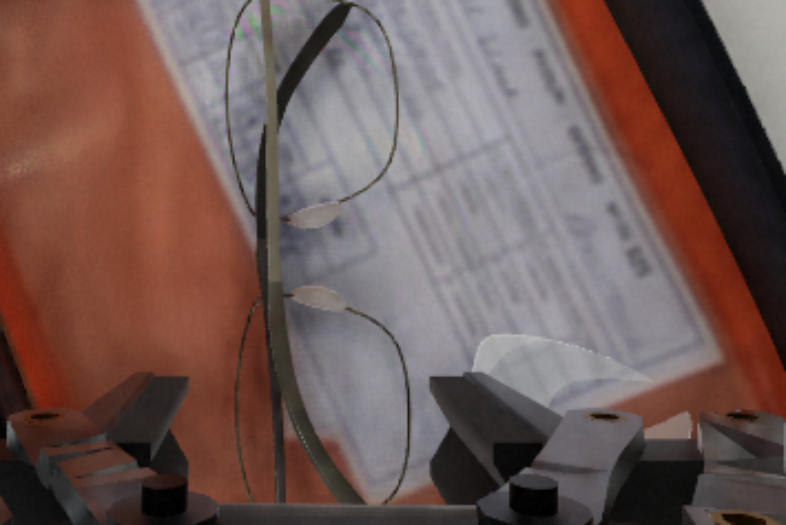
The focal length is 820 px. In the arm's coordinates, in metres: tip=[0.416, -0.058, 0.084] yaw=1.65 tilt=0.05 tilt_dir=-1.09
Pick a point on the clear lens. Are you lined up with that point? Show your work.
Clear lens: at (519, 368)
Where the gripper would land: (309, 403)
Gap right in the picture ~ 0.050 m
Gap up in the picture ~ 0.009 m
Picture right, in the arm's axes = (cos(yaw), sin(yaw)) = (cos(1.65), sin(1.65)) = (-0.079, 0.997)
Picture up, in the arm's axes = (-sin(yaw), cos(yaw)) = (-0.997, -0.079)
Move = gap right * picture right + gap up * picture up = 0.050 * (-0.079, 0.997) + 0.009 * (-0.997, -0.079) = (-0.013, 0.049) m
Goal = tip + move = (0.416, -0.058) + (-0.013, 0.049) = (0.403, -0.009) m
Length of the move = sqrt((-0.013)**2 + 0.049**2) = 0.051 m
Lined up (within 0.02 m)? 0.051 >= 0.02, so no
